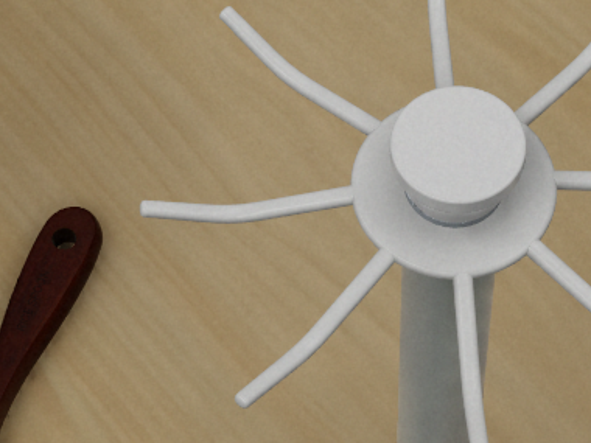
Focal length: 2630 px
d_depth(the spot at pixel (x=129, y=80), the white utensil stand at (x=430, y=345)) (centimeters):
48.1
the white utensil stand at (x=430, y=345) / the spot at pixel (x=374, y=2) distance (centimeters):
50.8
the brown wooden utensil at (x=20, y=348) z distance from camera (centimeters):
95.6
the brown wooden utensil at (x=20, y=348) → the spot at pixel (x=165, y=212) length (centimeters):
46.7
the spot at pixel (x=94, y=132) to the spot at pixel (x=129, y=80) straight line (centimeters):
2.7
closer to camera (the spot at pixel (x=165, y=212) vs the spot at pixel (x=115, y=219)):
spot at pixel (x=165, y=212)
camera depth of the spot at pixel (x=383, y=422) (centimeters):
95.5
